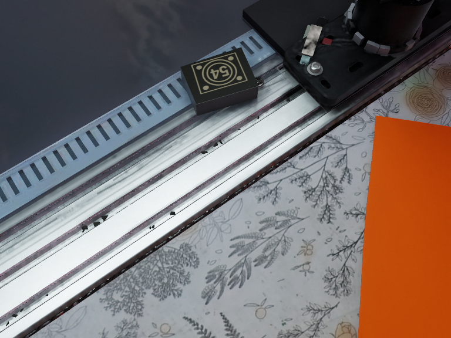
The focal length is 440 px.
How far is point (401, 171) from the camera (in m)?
0.39
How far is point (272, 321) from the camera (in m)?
0.34
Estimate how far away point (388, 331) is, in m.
0.34
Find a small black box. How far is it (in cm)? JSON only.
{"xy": [205, 77], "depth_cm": 40.0}
